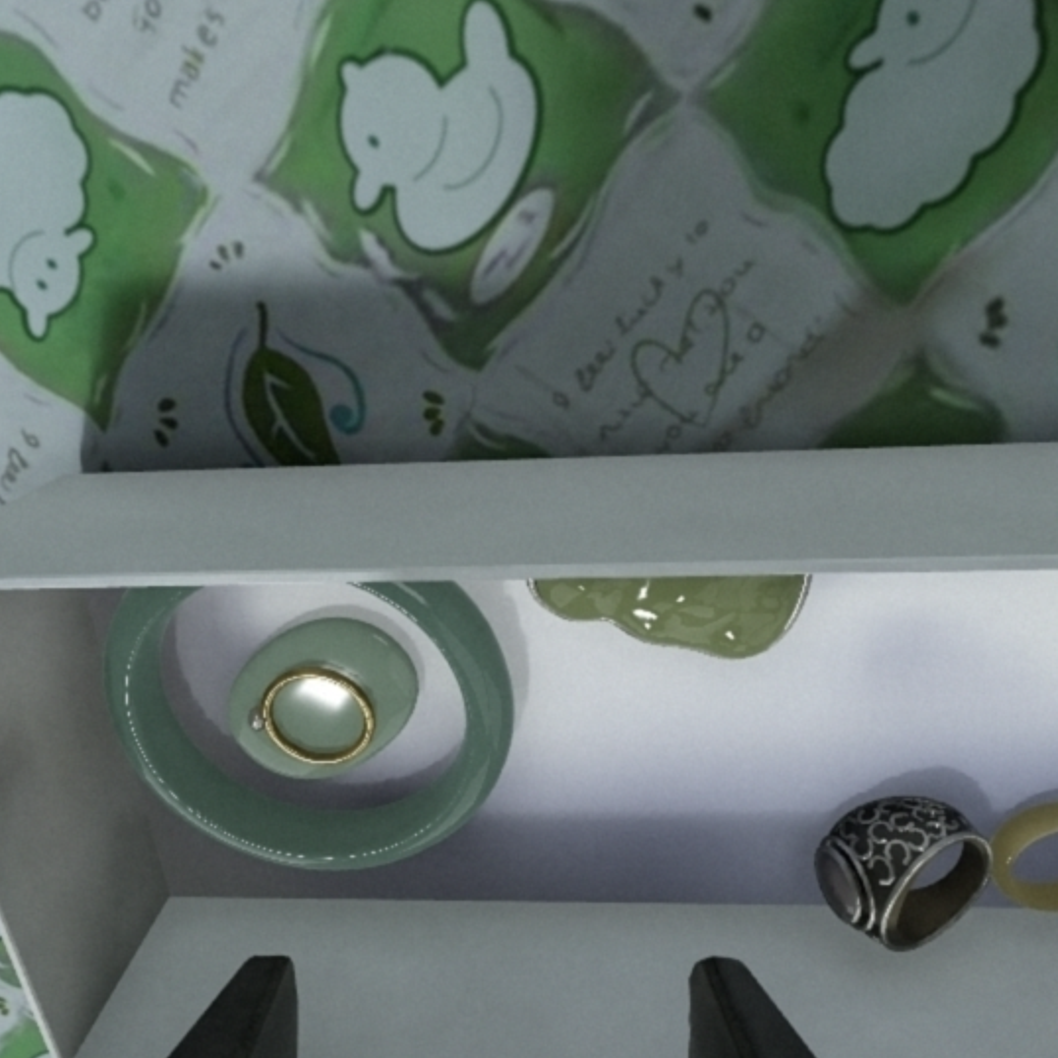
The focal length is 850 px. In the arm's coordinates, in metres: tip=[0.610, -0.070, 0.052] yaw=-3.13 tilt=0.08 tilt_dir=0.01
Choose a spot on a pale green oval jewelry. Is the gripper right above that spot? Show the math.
Pale green oval jewelry: at (362, 655)
Where the gripper would land: (521, 691)
Gap right in the picture ≈ -0.027 m
Gap up in the picture ≈ 0.008 m
Picture right, in the arm's axes = (cos(yaw), sin(yaw)) = (cos(-3.13), sin(-3.13)) = (-1.000, -0.012)
Picture up, in the arm's axes = (-sin(yaw), cos(yaw)) = (0.012, -1.000)
Move = gap right * picture right + gap up * picture up = -0.027 * (-1.000, -0.012) + 0.008 * (0.012, -1.000) = (0.027, -0.008) m
Target = tip + move = (0.610, -0.070) + (0.027, -0.008) = (0.637, -0.078) m
Distance to move = sqrt(0.027^2 + (-0.008)^2) = 0.028 m
Lined up (within 0.02 m)? 0.028 >= 0.02, so no
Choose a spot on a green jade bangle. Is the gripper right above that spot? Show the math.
Green jade bangle: at (126, 687)
Where the gripper would land: (521, 691)
Gap right in the picture ≈ -0.065 m
Gap up in the picture ≈ 0.004 m
Picture right, in the arm's axes = (cos(yaw), sin(yaw)) = (cos(-3.13), sin(-3.13)) = (-1.000, -0.012)
Picture up, in the arm's axes = (-sin(yaw), cos(yaw)) = (0.012, -1.000)
Move = gap right * picture right + gap up * picture up = -0.065 * (-1.000, -0.012) + 0.004 * (0.012, -1.000) = (0.065, -0.003) m
Target = tip + move = (0.610, -0.070) + (0.065, -0.003) = (0.675, -0.073) m
Distance to move = sqrt(0.065^2 + (-0.003)^2) = 0.065 m
Lined up (within 0.02 m)? 0.065 >= 0.02, so no
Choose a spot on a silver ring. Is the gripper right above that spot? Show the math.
Silver ring: at (895, 846)
Where the gripper would land: (521, 691)
Gap right in the picture ≈ 0.066 m
Gap up in the picture ≈ -0.019 m
Picture right, in the arm's axes = (cos(yaw), sin(yaw)) = (cos(-3.13), sin(-3.13)) = (-1.000, -0.012)
Picture up, in the arm's axes = (-sin(yaw), cos(yaw)) = (0.012, -1.000)
Move = gap right * picture right + gap up * picture up = 0.066 * (-1.000, -0.012) + (-0.019) * (0.012, -1.000) = (-0.066, 0.018) m
Target = tip + move = (0.610, -0.070) + (-0.066, 0.018) = (0.544, -0.052) m
Distance to move = sqrt((-0.066)^2 + 0.018^2) = 0.068 m
Lined up (within 0.02 m)? 0.068 >= 0.02, so no
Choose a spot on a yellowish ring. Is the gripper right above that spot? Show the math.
Yellowish ring: at (1049, 897)
Where the gripper would land: (521, 691)
Gap right in the picture ≈ 0.099 m
Gap up in the picture ≈ -0.034 m
Picture right, in the arm's axes = (cos(yaw), sin(yaw)) = (cos(-3.13), sin(-3.13)) = (-1.000, -0.012)
Picture up, in the arm's axes = (-sin(yaw), cos(yaw)) = (0.012, -1.000)
Move = gap right * picture right + gap up * picture up = 0.099 * (-1.000, -0.012) + (-0.034) * (0.012, -1.000) = (-0.099, 0.033) m
Target = tip + move = (0.610, -0.070) + (-0.099, 0.033) = (0.511, -0.037) m
Distance to move = sqrt((-0.099)^2 + 0.033^2) = 0.104 m
Lined up (within 0.02 m)? 0.104 >= 0.02, so no
